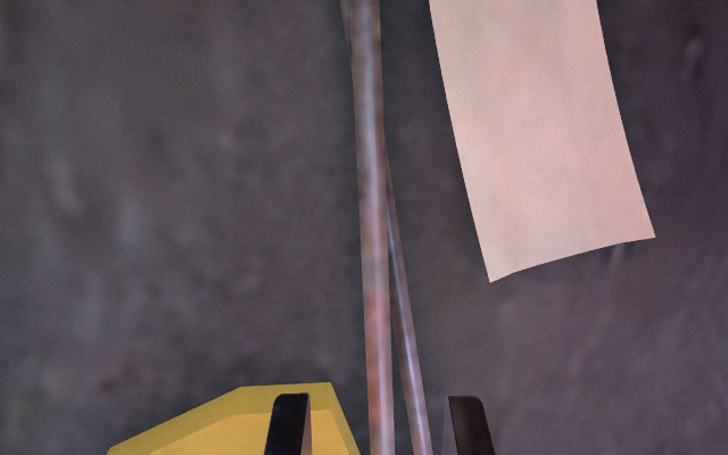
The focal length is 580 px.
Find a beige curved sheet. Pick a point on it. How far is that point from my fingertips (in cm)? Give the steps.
Where the fingertips would meet: at (377, 426), depth ≈ 11.9 cm
Beige curved sheet: at (536, 68), depth ≈ 14.8 cm
Ahead = object depth - fingertip depth = 14.8 - 11.9 = 2.9 cm
Right of the fingertips ≈ 4.1 cm
Down from the fingertips ≈ -8.2 cm
Total distance = √(ahead² + right² + down²) = √(2.9² + 4.1² + (-8.2)²) = 9.6 cm
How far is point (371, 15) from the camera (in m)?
0.128
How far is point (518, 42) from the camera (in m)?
0.145
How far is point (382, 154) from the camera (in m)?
0.138
